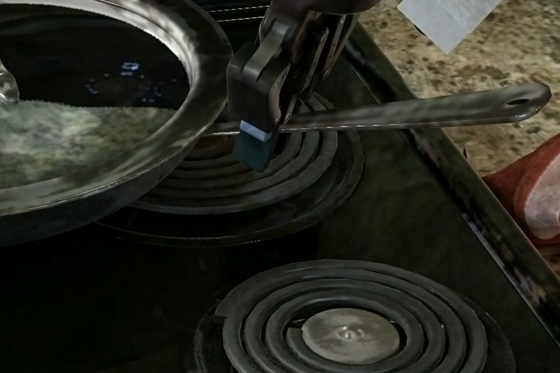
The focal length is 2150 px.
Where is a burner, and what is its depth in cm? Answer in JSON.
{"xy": [366, 352], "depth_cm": 117.1}
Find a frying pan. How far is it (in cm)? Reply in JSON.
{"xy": [27, 219], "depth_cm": 119.7}
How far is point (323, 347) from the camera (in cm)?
117.3
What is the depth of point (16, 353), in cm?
117.5
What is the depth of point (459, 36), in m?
1.086
